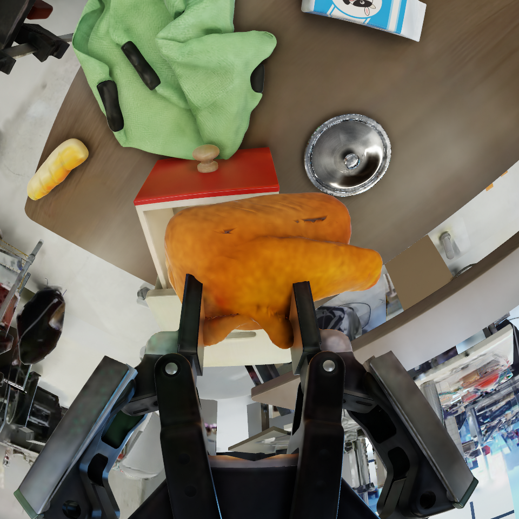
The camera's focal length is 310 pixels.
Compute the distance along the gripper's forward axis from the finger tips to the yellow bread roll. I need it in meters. 0.174
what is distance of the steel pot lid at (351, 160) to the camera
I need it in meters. 0.282
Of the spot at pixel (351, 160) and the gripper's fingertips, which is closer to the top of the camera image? the spot at pixel (351, 160)
